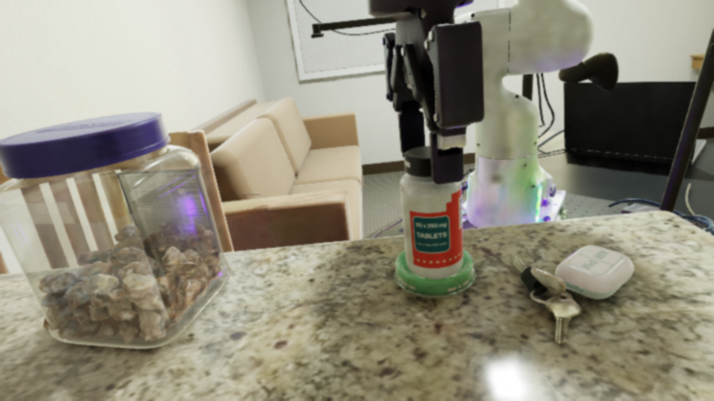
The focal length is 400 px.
Query: How far are the white bottle at (434, 258) and the green lid at (462, 284) from each other?
Result: 3.8 centimetres.
Query: Estimate how far from the lens the white bottle at (434, 258) is.
Result: 33.2 centimetres.
Query: I'm trying to tell which is farther from the camera, the green lid at (462, 284) or the keys at (564, 314).
Result: The green lid.
